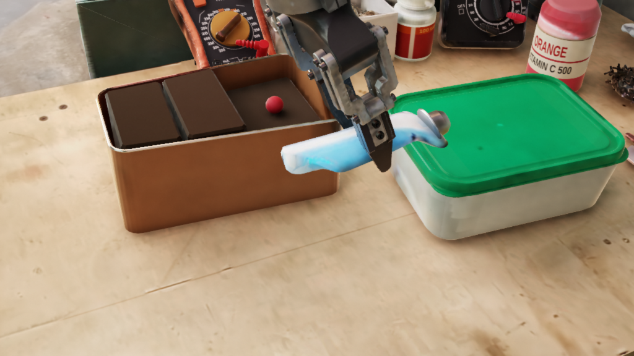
Q1. Identify the one closer to the camera: the green lidded tub at [426, 201] or the red banana plug at [262, 50].
A1. the green lidded tub

Q2. between the surface at [85, 46] and the surface at [407, 199] which is further from camera
A2. the surface at [85, 46]

Q3. Give an estimate of the distance between the red banana plug at [262, 50] and the green lidded tub at [426, 201].
A3. 24.7 cm

Q4. Could you check if the surface at [140, 122] is closer to the camera than 40 cm?
A4. no

Q5. Straight-line distance, the surface at [303, 152] to the surface at [140, 122]?
A5. 16.6 cm

Q6. Okay, the surface at [198, 225] versus the surface at [303, 152]: which one's closer to the camera?
A6. the surface at [303, 152]

